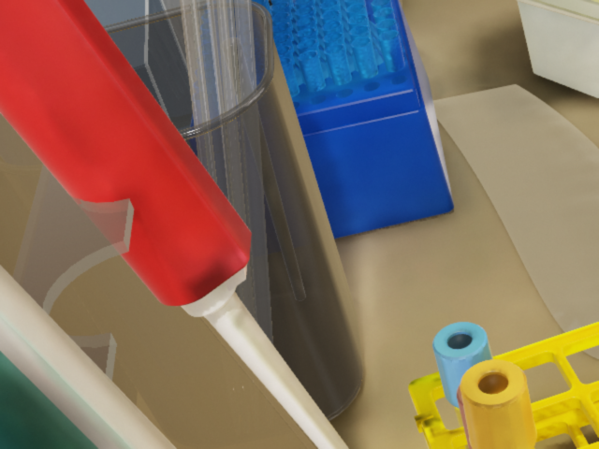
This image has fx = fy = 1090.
Quick one: depth of the red pipette near [80, 114]?
Options: 235 millimetres | 513 millimetres | 1119 millimetres
235 millimetres
Quick one: depth of the clear pipette near [201, 15]?
Options: 843 millimetres | 395 millimetres
395 millimetres
Quick one: depth of the point at [6, 340]?
Options: 157 millimetres | 75 millimetres
157 millimetres
Quick one: depth of the point at [19, 338]?
Options: 269 millimetres | 157 millimetres
157 millimetres
Quick one: depth of the point at [226, 246]?
Options: 403 millimetres | 259 millimetres
259 millimetres
Quick one: depth of the point at [564, 371]?
Options: 655 millimetres | 3009 millimetres | 1404 millimetres | 306 millimetres
306 millimetres
What is the true 3D distance from the red pipette near [80, 114] to the clear pipette near [201, 15]?
Options: 350 millimetres | 168 millimetres
168 millimetres
how far away is the point at [19, 338] from the point at [6, 340]
2 millimetres
